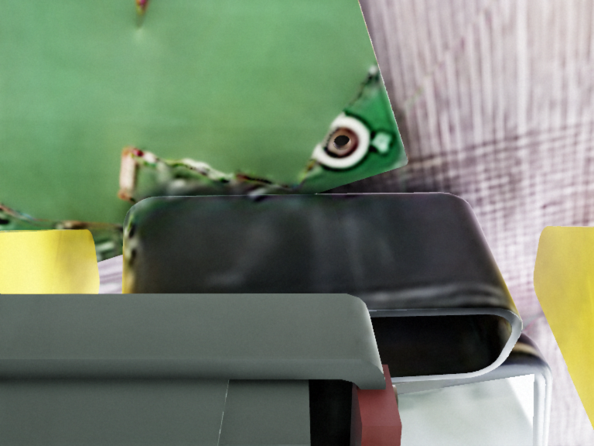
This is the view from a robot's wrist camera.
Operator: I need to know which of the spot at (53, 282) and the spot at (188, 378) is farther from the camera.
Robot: The spot at (53, 282).
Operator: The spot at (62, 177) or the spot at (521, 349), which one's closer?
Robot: The spot at (62, 177).
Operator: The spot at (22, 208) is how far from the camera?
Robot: 12.2cm.
